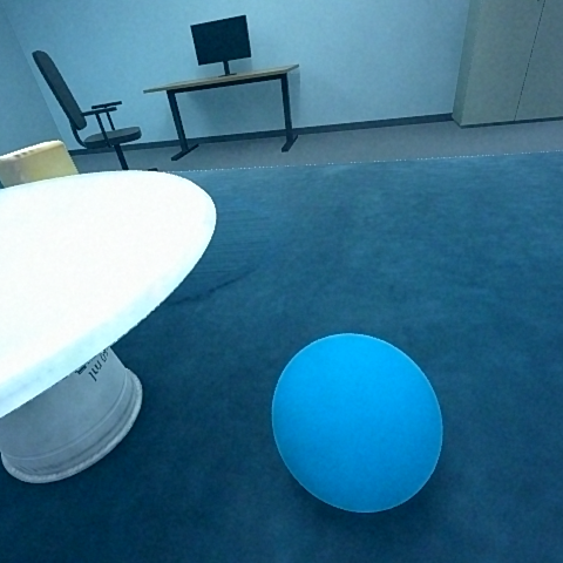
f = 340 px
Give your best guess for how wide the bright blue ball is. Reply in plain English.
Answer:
Probably around 5.7 cm.
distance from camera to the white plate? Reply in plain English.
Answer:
It's roughly 16.3 cm from the lens.
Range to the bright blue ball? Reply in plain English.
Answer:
Estimated at 10.4 cm.
